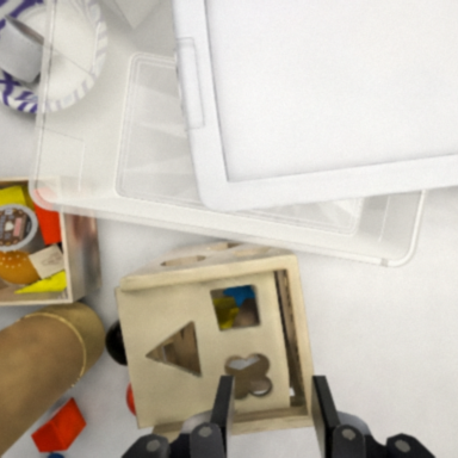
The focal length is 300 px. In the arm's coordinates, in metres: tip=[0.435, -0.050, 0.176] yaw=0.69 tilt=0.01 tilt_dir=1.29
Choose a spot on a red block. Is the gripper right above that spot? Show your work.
Red block: at (48, 434)
Where the gripper would land: (268, 327)
Offset right in the image ≈ -0.250 m
Offset up in the image ≈ -0.167 m
Image right, in the arm's axes = (cos(yaw), sin(yaw)) = (cos(0.69), sin(0.69)) = (0.771, 0.637)
Image up, in the arm's axes = (-sin(yaw), cos(yaw)) = (-0.637, 0.771)
Move = offset right × image right + offset up × image up = -0.250 × (0.771, 0.637) + (-0.167) × (-0.637, 0.771) = (-0.086, -0.288) m
Goal = tip + move = (0.435, -0.050) + (-0.086, -0.288) = (0.349, -0.338) m
Distance to move = √((-0.086)² + (-0.288)²) = 0.301 m
Lined up (within 0.02 m)? 0.301 ≥ 0.02, so no
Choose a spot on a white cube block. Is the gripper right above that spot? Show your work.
White cube block: at (48, 258)
Where the gripper would land: (268, 327)
Offset right in the image ≈ -0.240 m
Offset up in the image ≈ 0.039 m
Image right, in the arm's axes = (cos(yaw), sin(yaw)) = (cos(0.69), sin(0.69)) = (0.771, 0.637)
Image up, in the arm's axes = (-sin(yaw), cos(yaw)) = (-0.637, 0.771)
Move = offset right × image right + offset up × image up = -0.240 × (0.771, 0.637) + 0.039 × (-0.637, 0.771) = (-0.210, -0.123) m
Goal = tip + move = (0.435, -0.050) + (-0.210, -0.123) = (0.225, -0.173) m
Distance to move = √((-0.210)² + (-0.123)²) = 0.243 m
Lined up (within 0.02 m)? 0.243 ≥ 0.02, so no
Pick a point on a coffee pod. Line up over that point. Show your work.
Coffee pod: at (26, 237)
Where the gripper would land: (268, 327)
Offset right in the image ≈ -0.245 m
Offset up in the image ≈ 0.063 m
Image right, in the arm's axes = (cos(yaw), sin(yaw)) = (cos(0.69), sin(0.69)) = (0.771, 0.637)
Image up, in the arm's axes = (-sin(yaw), cos(yaw)) = (-0.637, 0.771)
Move = offset right × image right + offset up × image up = -0.245 × (0.771, 0.637) + 0.063 × (-0.637, 0.771) = (-0.229, -0.107) m
Goal = tip + move = (0.435, -0.050) + (-0.229, -0.107) = (0.206, -0.157) m
Distance to move = √((-0.229)² + (-0.107)²) = 0.253 m
Already lined up (within 0.02 m)? 0.253 ≥ 0.02, so no
